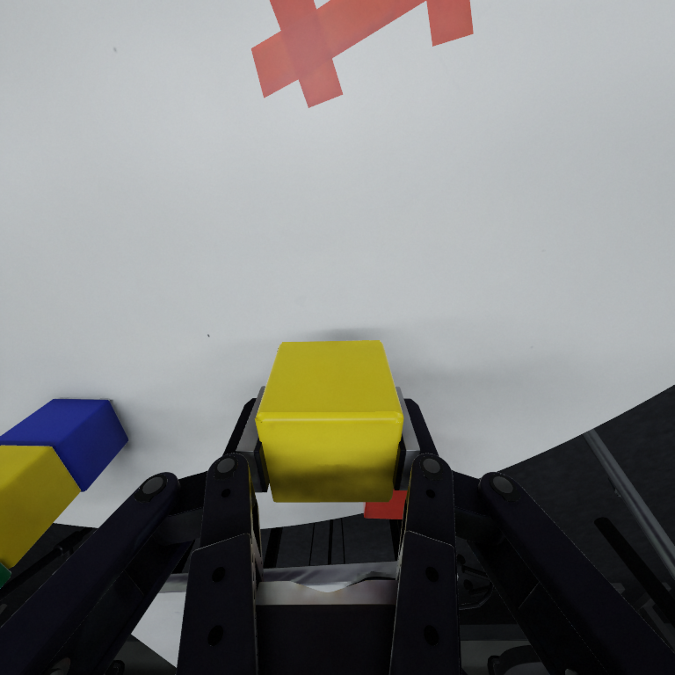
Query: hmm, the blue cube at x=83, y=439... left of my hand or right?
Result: Left.
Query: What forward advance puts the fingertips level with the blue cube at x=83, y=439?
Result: Roughly 0.042m.
